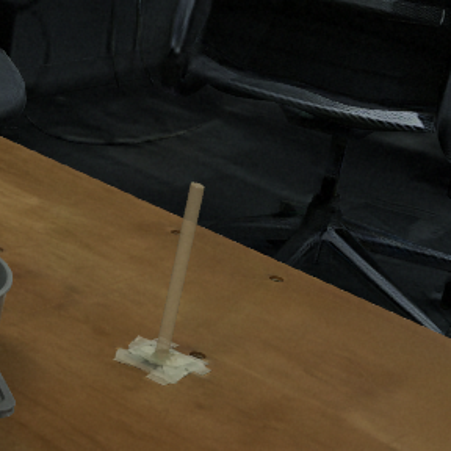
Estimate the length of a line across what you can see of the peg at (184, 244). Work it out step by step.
Physical span ≈ 9.7 cm
Edges: (160, 359), (198, 183)
Apparent span = √((198 − 160)² + (359 − 183)²) = 180 px
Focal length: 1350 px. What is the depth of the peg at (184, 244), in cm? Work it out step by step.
Depth = focal length × physical span / apparent span = 1350 × 9.7 / 180 = 72.7 cm
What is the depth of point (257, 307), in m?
0.81
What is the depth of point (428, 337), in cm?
79.9
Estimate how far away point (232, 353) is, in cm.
74.6
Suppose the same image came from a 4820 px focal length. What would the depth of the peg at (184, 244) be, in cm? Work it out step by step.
Depth = focal length × physical span / apparent span = 4820 × 9.7 / 180 = 259.7 cm
